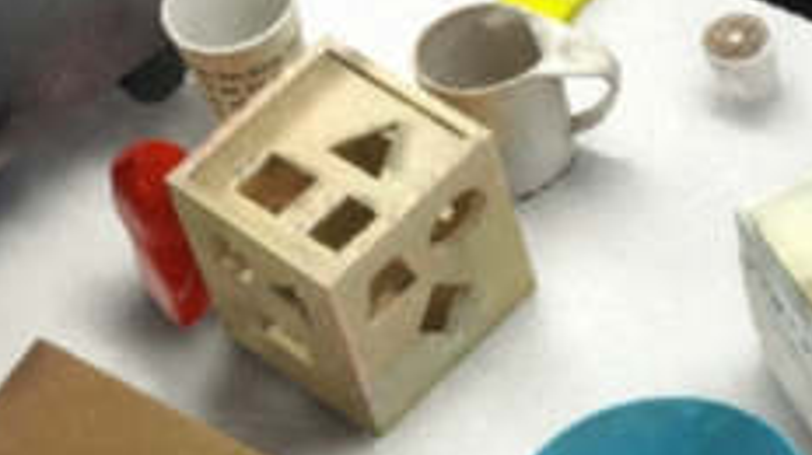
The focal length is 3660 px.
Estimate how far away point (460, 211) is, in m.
2.216
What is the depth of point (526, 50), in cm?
227.7
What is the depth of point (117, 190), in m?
2.223
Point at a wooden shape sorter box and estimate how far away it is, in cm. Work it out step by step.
Position in the image: (351, 351)
Endpoints: (238, 112), (475, 349)
Apparent span = sqrt((475 - 238)**2 + (349 - 112)**2) = 335 px
Actual span ~ 20.2 cm
Distance from the camera = focal length * actual span / apparent span = 3660 * 20.2 / 335 = 220.7 cm
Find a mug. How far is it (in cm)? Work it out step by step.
Position in the image: (460, 50)
Endpoints: (463, 7), (577, 146)
Apparent span = sqrt((577 - 463)**2 + (146 - 7)**2) = 180 px
Actual span ~ 11.4 cm
Distance from the camera = focal length * actual span / apparent span = 3660 * 11.4 / 180 = 231.8 cm
